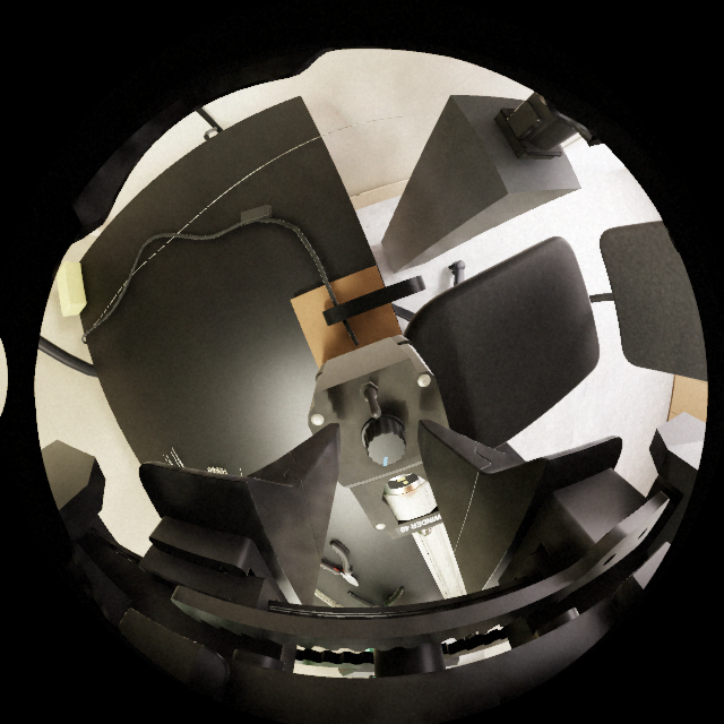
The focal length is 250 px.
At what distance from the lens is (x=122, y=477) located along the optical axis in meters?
0.230

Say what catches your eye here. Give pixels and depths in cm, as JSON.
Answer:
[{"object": "control knob", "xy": [387, 450], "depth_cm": 10.5}, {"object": "pale yellow block", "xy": [79, 306], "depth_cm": 17.9}]

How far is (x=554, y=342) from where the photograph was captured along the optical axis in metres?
0.572

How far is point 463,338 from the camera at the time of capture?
1.848 ft

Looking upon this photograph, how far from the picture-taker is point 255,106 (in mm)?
222

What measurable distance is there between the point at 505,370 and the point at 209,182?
690 millimetres

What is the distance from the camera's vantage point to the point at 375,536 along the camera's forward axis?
0.898 ft

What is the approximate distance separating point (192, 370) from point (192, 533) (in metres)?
0.231

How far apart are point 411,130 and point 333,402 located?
673 mm

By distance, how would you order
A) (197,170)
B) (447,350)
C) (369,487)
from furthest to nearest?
1. (447,350)
2. (197,170)
3. (369,487)

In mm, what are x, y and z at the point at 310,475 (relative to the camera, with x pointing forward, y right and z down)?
(62, -14, 30)

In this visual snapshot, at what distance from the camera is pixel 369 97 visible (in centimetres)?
28.4

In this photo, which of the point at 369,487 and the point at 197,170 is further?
the point at 197,170

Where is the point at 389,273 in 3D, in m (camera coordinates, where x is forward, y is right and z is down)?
(0.962, 0.110, -0.351)

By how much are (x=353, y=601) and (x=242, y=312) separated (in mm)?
507

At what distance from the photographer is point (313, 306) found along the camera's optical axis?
0.202 m

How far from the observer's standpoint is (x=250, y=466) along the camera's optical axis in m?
0.244

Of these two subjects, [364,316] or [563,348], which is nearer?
[364,316]
